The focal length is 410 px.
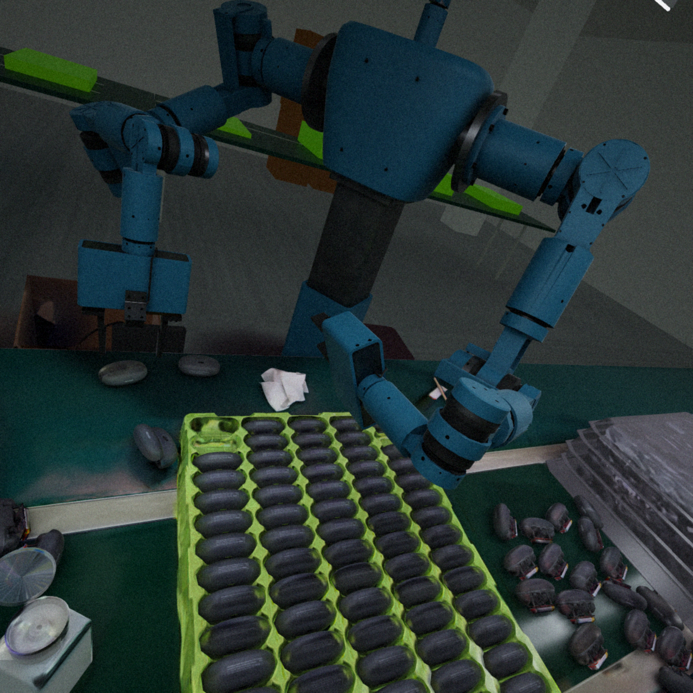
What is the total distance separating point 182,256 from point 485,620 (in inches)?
25.27

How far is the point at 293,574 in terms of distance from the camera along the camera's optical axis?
1.582 ft

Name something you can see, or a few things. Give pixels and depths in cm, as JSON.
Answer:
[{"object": "dark oval case", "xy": [354, 613], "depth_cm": 46.1}, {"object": "grey rounded casing", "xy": [540, 525], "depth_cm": 66.8}, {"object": "grey earbud case", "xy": [117, 378], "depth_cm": 63.6}]

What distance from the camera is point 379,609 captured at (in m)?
0.47

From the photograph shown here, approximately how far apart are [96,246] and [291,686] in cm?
56.7

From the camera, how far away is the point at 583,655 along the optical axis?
516mm

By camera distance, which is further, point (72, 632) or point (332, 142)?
point (332, 142)

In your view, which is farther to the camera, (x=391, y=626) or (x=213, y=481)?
(x=213, y=481)

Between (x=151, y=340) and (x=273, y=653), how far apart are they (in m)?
0.83

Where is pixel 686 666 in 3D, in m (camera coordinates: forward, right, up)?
(0.552, 0.462, -0.435)

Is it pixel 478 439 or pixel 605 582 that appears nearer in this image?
pixel 478 439

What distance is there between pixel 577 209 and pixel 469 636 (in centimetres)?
60.9

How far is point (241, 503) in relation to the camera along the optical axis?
1.733 feet

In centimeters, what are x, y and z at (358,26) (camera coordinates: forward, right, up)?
(69.4, 2.0, 54.8)

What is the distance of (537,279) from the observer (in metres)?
0.63

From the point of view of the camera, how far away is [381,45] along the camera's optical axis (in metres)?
0.68

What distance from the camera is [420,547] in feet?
1.85

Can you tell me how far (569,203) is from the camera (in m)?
0.69
